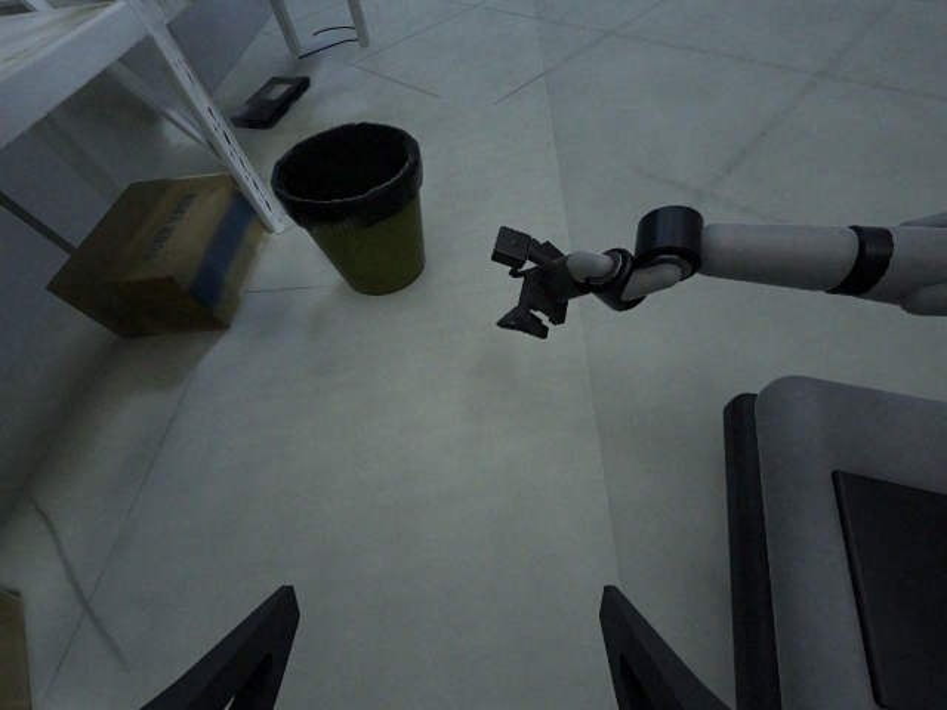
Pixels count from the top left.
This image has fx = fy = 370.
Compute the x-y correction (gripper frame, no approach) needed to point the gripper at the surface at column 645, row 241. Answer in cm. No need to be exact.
Go 18 centimeters right and 8 centimeters up.

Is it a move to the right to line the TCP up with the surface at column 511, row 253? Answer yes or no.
yes

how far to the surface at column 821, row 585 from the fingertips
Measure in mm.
I estimate 447 millimeters.

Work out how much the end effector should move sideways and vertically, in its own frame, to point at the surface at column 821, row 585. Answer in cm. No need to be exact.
The gripper should go 34 centimeters right and 23 centimeters down.

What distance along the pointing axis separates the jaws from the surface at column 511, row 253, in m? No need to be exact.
About 0.39 meters along the axis.

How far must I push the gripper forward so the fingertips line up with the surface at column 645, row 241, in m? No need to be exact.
Around 0.32 meters to go.

